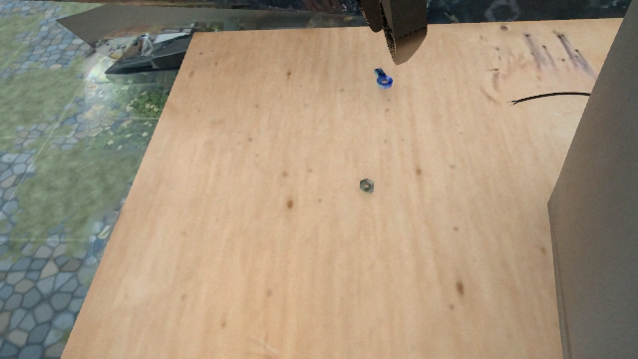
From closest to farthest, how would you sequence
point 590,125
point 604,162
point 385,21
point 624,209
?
point 624,209
point 604,162
point 590,125
point 385,21

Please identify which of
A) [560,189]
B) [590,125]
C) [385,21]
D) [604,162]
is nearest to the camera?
[604,162]

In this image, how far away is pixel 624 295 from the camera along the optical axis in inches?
6.18

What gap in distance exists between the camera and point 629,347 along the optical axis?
0.491 ft

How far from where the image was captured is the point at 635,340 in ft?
0.478

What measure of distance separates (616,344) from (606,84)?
0.400 feet

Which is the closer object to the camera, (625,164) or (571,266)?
(625,164)

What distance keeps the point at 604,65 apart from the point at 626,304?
0.393 feet

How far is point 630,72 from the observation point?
169 millimetres

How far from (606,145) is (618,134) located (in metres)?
0.013

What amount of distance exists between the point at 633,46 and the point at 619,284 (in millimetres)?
103

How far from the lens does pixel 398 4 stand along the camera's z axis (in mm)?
273

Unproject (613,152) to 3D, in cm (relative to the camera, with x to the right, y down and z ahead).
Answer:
(13.4, -1.2, 17.7)

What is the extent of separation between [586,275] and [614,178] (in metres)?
0.056

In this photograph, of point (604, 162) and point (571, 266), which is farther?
point (571, 266)

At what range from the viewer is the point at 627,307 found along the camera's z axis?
6.05 inches

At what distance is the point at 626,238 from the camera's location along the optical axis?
0.158m

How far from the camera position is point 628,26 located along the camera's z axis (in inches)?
6.97

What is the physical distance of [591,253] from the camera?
19.5cm

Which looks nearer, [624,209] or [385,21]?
[624,209]

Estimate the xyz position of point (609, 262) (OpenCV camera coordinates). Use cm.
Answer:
(12.9, 3.7, 17.3)

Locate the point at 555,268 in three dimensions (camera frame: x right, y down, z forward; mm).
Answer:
(153, 58, 252)
